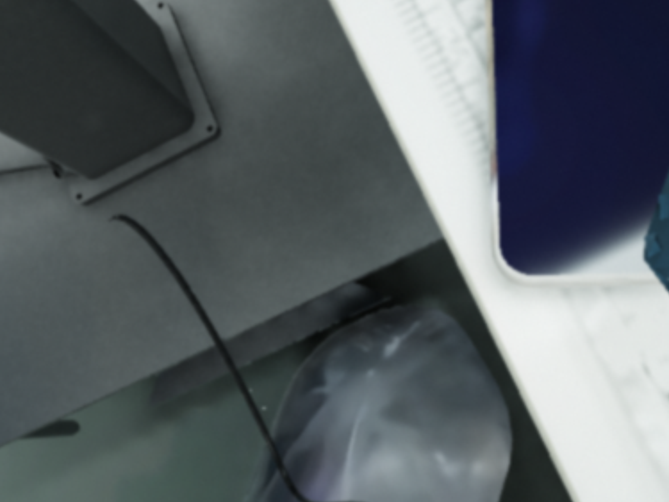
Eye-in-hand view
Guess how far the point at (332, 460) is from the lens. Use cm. 74.9 centimetres or so.
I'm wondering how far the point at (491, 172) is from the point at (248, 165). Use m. Straight line: 0.577 metres.
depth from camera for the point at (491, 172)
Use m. Approximately 0.185 metres.
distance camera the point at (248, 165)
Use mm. Somewhere near 744 millimetres.
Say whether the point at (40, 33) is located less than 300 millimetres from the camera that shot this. no
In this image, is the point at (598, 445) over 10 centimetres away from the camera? yes
